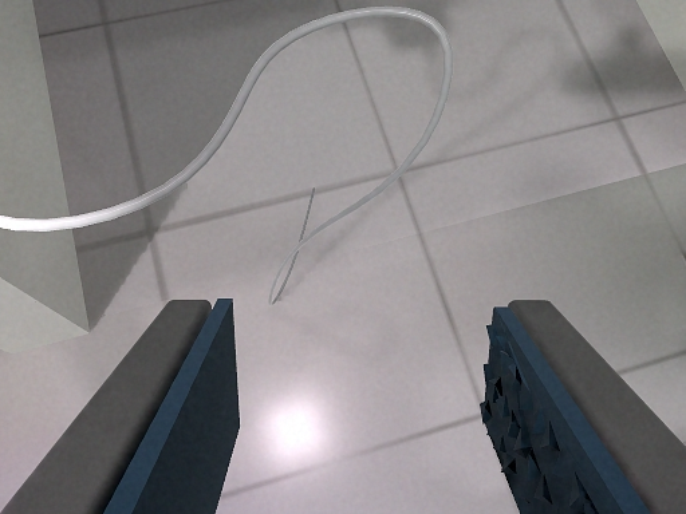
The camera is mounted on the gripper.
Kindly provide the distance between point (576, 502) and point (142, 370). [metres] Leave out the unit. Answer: 0.043
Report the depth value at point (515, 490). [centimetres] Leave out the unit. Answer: 7.1
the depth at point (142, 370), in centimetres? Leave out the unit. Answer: 6.4
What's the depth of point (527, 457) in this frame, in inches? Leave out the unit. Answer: 2.7
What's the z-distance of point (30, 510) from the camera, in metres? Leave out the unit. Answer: 0.044
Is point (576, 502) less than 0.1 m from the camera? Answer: Yes
